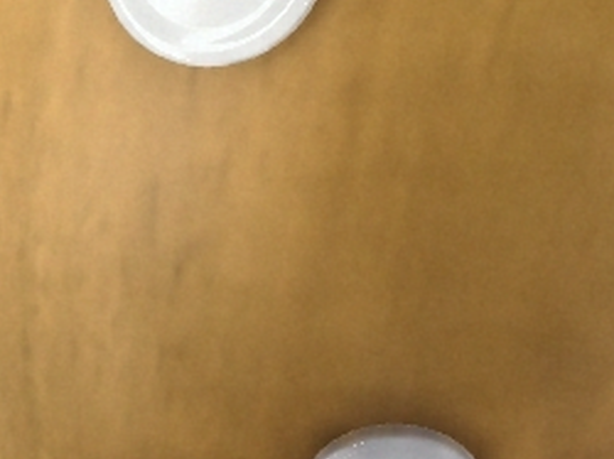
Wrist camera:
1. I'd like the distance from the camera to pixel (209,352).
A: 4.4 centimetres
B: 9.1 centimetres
B: 9.1 centimetres
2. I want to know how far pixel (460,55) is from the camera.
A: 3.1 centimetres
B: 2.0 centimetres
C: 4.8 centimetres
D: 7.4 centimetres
D: 7.4 centimetres
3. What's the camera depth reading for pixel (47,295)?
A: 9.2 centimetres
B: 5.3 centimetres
A: 9.2 centimetres
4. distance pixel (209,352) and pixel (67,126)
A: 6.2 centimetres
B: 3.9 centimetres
B: 3.9 centimetres
